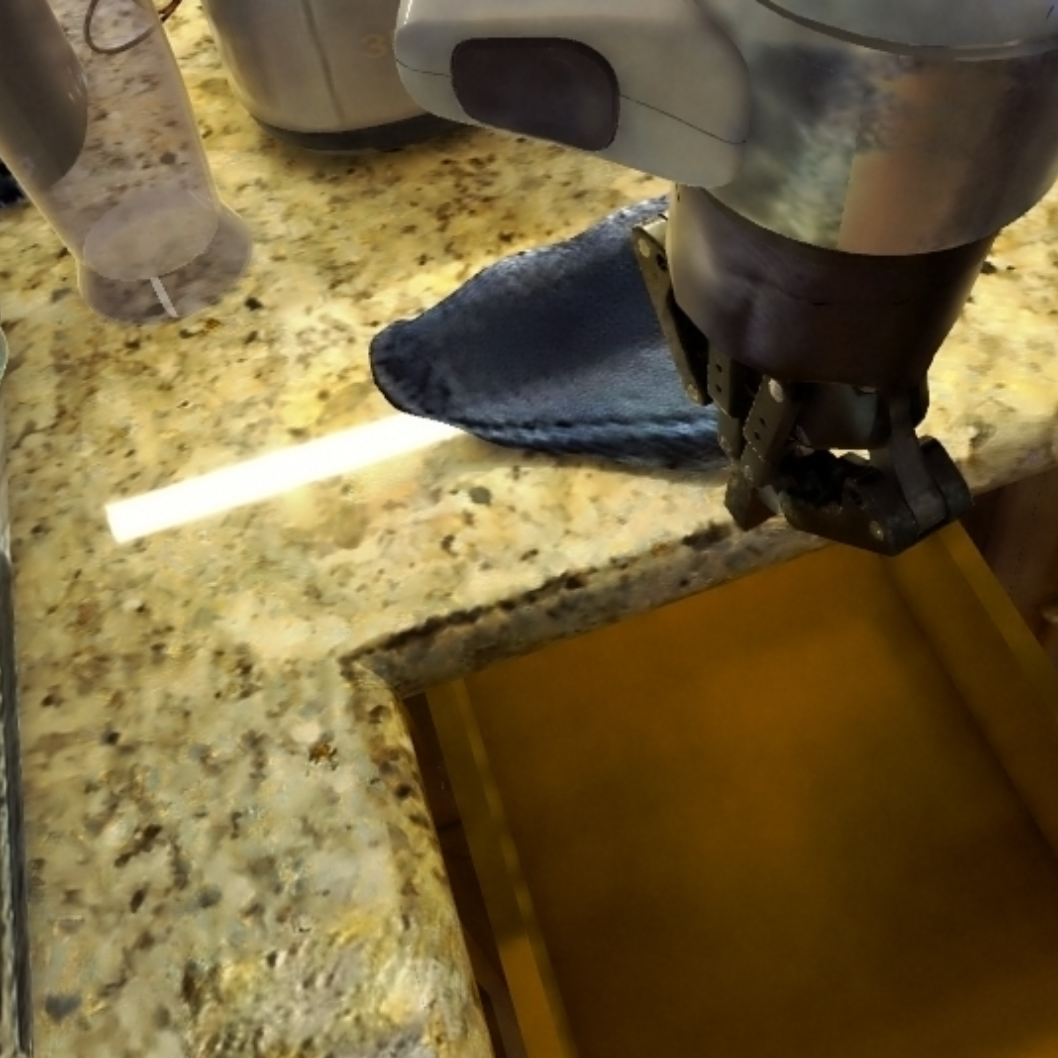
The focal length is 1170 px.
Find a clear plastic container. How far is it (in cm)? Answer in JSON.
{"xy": [117, 78], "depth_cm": 49.1}
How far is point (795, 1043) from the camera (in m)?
0.527
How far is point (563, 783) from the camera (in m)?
0.607
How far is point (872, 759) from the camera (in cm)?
60.2
